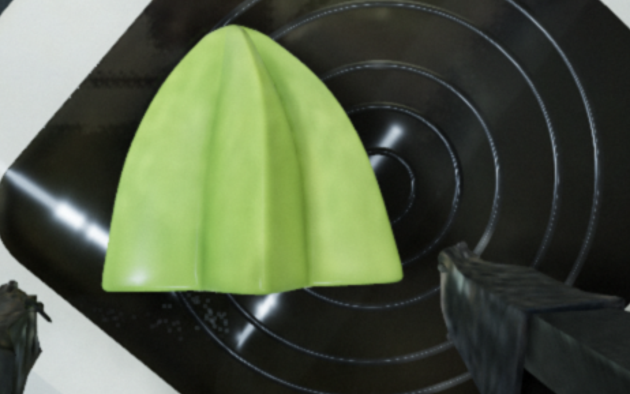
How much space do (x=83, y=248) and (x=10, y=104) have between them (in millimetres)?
32

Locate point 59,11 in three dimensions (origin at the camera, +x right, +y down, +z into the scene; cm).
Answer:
(-4.8, -3.5, 16.6)

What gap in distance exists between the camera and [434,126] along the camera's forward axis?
181 millimetres

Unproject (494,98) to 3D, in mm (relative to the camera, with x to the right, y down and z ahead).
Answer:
(34, -19, 182)

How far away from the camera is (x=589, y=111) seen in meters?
0.185

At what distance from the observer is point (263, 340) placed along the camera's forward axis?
0.187 meters

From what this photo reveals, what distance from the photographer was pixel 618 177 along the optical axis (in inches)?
7.43

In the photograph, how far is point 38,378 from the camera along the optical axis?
183 millimetres

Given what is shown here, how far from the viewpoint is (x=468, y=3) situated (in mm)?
176

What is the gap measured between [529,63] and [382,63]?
29mm

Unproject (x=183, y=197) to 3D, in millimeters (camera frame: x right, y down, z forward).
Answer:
(-22, 0, 148)

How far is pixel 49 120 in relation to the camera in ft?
0.558

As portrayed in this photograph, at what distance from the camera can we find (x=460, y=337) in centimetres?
14.6

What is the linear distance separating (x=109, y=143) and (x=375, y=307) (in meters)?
0.063

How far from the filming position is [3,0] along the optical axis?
196 millimetres
